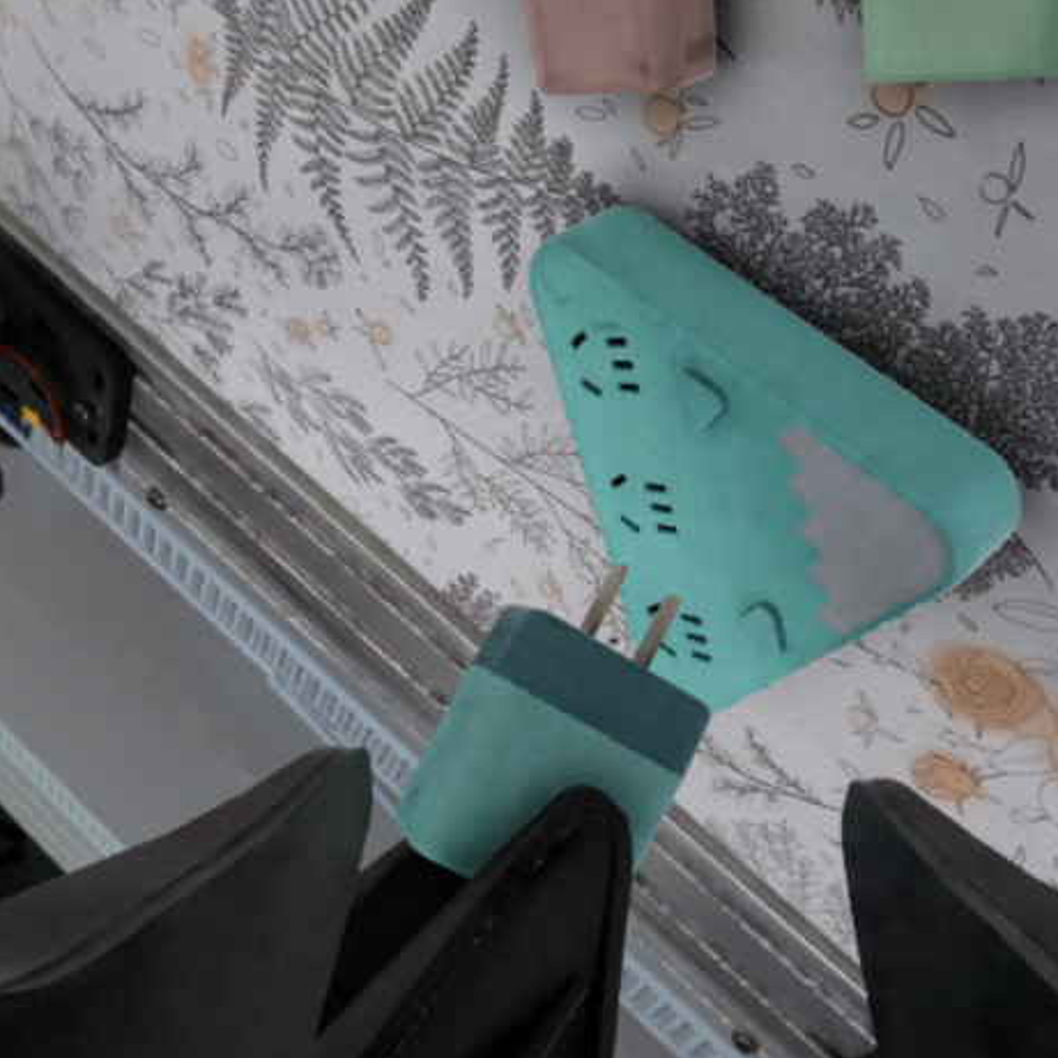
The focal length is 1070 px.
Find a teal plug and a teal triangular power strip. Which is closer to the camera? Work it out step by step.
Teal plug: at (539, 684), depth ≈ 18.6 cm
Teal triangular power strip: at (693, 484), depth ≈ 27.8 cm
Depths: 18.6 < 27.8
Closer to the camera: teal plug
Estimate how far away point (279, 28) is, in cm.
33.6
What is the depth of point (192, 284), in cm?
41.8
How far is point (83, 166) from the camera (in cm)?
42.2
